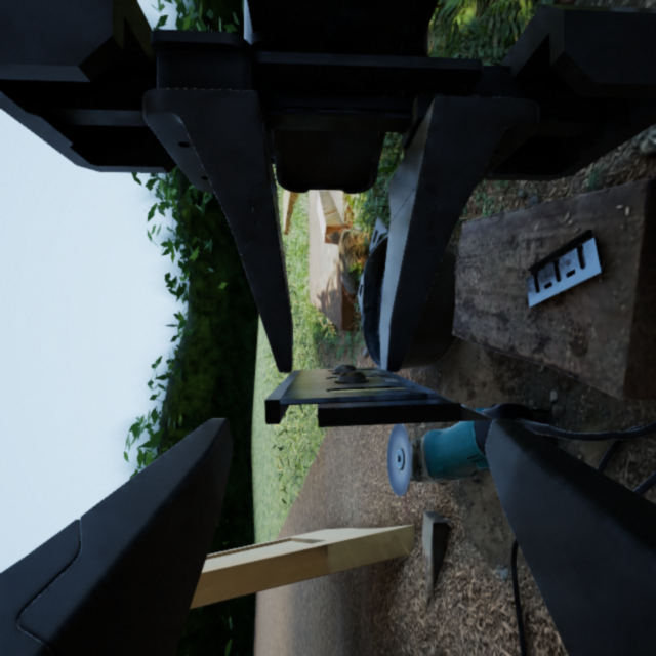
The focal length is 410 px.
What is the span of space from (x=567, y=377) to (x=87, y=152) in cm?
44.7

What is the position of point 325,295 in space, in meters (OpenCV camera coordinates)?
(-0.008, -0.097, 1.230)

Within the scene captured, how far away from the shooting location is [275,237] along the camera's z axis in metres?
0.109

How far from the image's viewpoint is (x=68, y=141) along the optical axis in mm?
132

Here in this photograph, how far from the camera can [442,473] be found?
1.736ft

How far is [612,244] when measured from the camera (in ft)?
0.959

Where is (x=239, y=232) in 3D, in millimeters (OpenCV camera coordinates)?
(-23, -25, 108)

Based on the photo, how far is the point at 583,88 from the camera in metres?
0.105

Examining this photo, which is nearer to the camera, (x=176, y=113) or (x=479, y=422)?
(x=176, y=113)

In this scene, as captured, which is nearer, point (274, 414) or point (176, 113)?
point (274, 414)

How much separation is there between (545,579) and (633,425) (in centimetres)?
34.0

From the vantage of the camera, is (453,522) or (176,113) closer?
(176,113)

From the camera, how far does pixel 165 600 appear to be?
64 mm

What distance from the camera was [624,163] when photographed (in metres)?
0.364

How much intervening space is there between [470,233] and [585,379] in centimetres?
24.5

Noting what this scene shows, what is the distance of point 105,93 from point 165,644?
0.454ft

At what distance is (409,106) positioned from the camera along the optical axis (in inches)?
4.96
